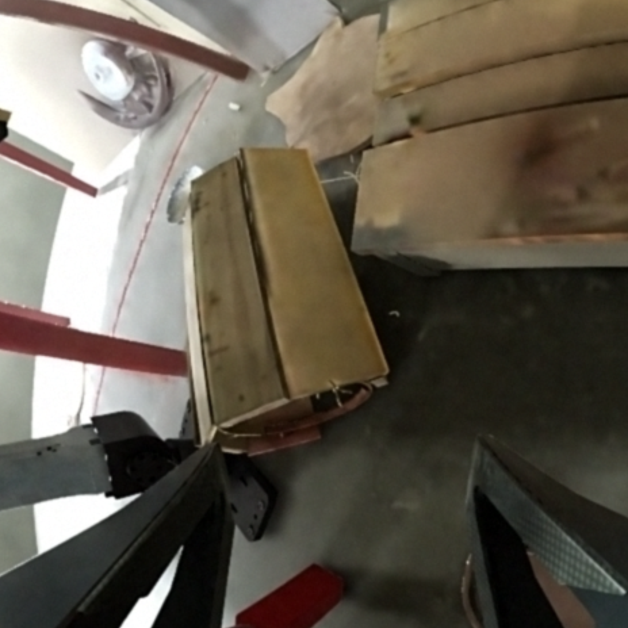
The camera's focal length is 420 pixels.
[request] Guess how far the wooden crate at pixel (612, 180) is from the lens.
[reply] 14.6 centimetres
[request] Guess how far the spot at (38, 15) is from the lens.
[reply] 38.4 centimetres
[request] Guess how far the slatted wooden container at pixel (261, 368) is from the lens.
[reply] 24.1 centimetres
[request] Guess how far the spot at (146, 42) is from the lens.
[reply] 49.5 centimetres
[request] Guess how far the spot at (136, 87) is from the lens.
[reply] 82.8 centimetres
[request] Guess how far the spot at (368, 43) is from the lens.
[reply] 39.0 centimetres
